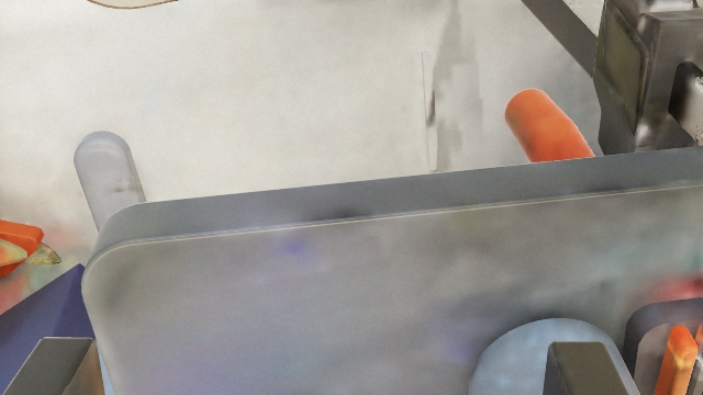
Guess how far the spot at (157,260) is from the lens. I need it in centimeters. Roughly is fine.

I'd say 21 cm.

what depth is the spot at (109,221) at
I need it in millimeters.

Its depth is about 217 mm.

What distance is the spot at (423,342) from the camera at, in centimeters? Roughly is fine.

Maybe 23 cm.

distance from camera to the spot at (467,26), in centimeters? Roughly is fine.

About 92 cm.

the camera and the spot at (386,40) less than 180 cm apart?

Yes.

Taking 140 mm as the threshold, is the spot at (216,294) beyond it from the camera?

Yes.

